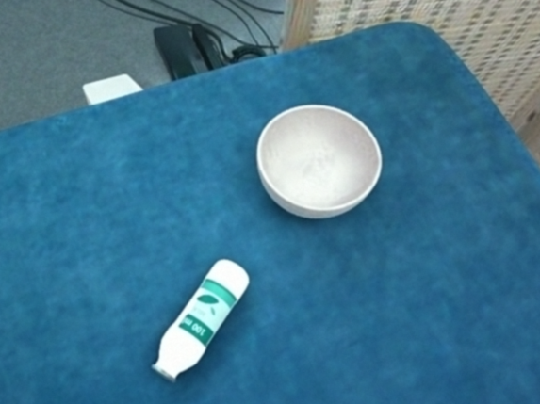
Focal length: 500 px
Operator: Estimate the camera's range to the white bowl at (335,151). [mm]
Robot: 521 mm
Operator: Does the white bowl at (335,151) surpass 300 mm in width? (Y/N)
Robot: N
